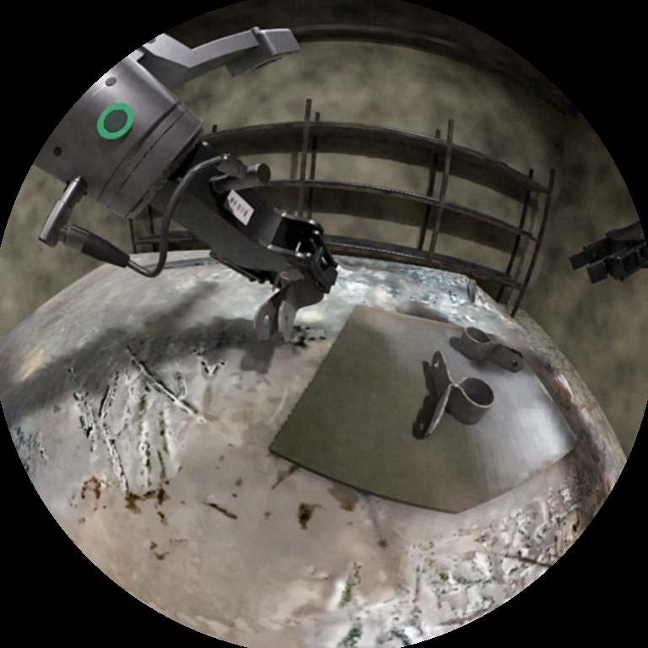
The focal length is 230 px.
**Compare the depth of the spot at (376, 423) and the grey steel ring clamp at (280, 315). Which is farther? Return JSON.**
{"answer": "spot at (376, 423)"}

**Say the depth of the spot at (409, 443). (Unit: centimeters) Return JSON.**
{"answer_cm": 14.5}

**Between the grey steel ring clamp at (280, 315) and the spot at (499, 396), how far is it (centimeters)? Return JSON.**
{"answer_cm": 22.8}

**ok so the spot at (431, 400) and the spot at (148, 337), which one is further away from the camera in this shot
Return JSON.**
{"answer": "spot at (148, 337)"}

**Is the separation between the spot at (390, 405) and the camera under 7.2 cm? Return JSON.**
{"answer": false}

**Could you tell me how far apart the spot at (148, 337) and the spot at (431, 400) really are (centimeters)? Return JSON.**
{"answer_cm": 32.4}

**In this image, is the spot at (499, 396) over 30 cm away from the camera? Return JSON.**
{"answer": false}

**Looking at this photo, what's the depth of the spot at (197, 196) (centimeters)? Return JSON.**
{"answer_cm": 7.6}

